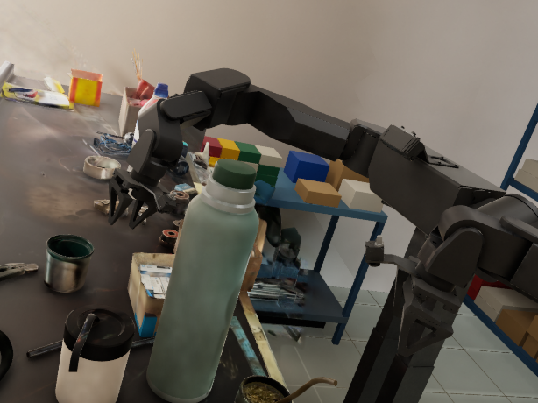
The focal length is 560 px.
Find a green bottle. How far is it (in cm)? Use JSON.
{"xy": [176, 354], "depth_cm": 70.8}
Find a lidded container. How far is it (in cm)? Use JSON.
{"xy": [102, 385], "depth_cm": 66.4}
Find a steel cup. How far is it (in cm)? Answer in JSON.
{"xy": [65, 272], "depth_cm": 87.7}
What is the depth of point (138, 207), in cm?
110.5
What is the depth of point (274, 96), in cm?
128.3
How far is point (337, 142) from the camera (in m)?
1.243
